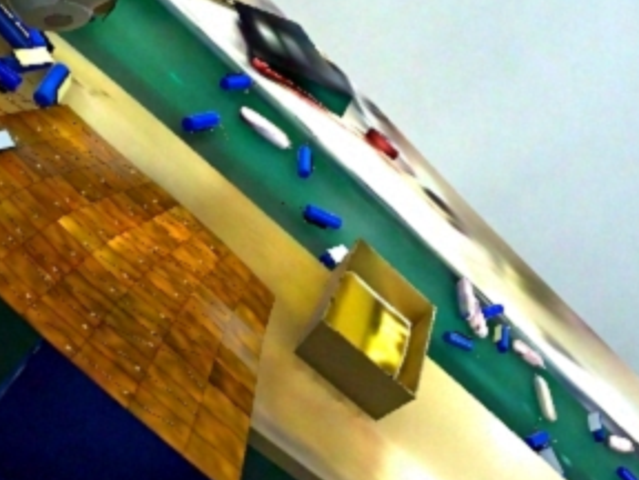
What's the distance to the black case at (267, 45) from the camera position (centimeters)? Answer: Close to 109.8 centimeters.
How far away from the viewer does the spot at (52, 138) sit (centimeters)? Answer: Around 65.2 centimeters.
I'd like the distance from the camera to the spot at (471, 238). (Unit: centimeters) Answer: The camera is 131.2 centimeters from the spot at (471, 238).
Estimate the distance that separates the spot at (631, 438) and the black case at (267, 45). (Unit: centimeters) Answer: 113.4 centimeters
I need to know which of the spot at (302, 38) and the spot at (345, 372) is farther from the camera. Answer: The spot at (302, 38) sits farther back.
Checking: how far is the spot at (345, 372) from the spot at (260, 125) (centimeters)? Answer: Roughly 45.6 centimeters in a straight line.
Next: the spot at (260, 125) or the spot at (631, 438), which is closer to the camera? Answer: The spot at (260, 125) is the nearer one.
